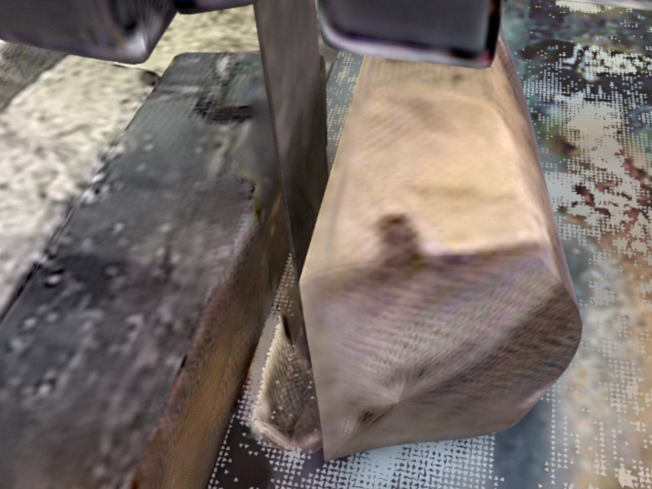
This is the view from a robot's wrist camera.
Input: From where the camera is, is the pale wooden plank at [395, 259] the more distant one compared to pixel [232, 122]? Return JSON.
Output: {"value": false}
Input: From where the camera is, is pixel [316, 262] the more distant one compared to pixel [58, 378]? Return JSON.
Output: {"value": false}
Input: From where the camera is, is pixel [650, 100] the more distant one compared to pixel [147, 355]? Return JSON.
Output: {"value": true}
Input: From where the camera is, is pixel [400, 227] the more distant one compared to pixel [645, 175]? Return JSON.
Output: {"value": false}
